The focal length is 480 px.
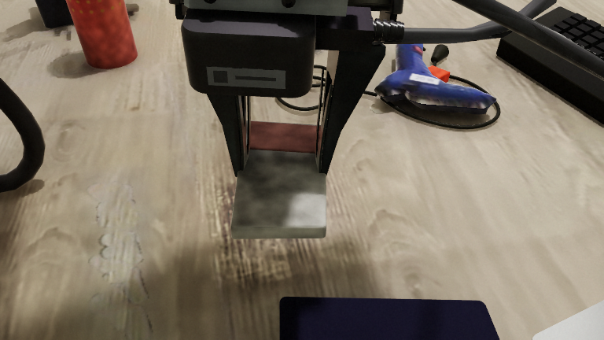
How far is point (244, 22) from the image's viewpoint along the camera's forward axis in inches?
5.93

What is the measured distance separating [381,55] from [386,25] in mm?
51

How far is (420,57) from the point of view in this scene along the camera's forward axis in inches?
21.23

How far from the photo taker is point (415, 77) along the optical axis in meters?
0.500

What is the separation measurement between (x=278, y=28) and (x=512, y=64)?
1.626 ft

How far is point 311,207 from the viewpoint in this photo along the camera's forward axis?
0.235 metres

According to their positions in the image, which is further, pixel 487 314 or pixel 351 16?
pixel 487 314

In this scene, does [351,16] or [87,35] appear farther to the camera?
[87,35]

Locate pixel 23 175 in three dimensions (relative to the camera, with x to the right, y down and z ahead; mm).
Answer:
(-232, 5, 403)

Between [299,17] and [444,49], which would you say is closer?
[299,17]

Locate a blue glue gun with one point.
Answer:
[433, 91]

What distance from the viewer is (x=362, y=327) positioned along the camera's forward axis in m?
0.270

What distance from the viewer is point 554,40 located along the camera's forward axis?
143 mm

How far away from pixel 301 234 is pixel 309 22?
10.7cm

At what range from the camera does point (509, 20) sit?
0.142 meters

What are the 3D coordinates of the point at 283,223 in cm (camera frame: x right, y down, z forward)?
(-0.9, 2.5, 22.5)

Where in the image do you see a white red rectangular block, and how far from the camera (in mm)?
(277, 201), 238 mm

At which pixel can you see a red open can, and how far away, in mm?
[96, 17], 516 mm

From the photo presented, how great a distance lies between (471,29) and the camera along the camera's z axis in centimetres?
16.6

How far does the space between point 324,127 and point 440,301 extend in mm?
128
